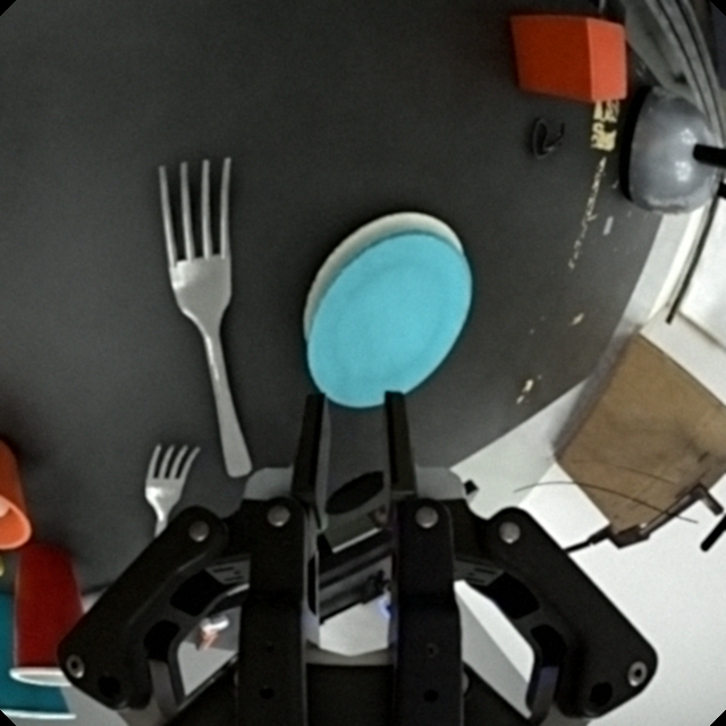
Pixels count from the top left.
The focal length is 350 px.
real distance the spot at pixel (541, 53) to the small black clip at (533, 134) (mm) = 55
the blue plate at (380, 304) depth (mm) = 167
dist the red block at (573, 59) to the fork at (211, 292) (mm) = 197
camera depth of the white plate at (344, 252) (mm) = 144
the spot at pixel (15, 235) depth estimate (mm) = 72
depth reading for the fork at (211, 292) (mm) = 128
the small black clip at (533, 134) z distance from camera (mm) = 156
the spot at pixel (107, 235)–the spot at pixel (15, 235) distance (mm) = 39
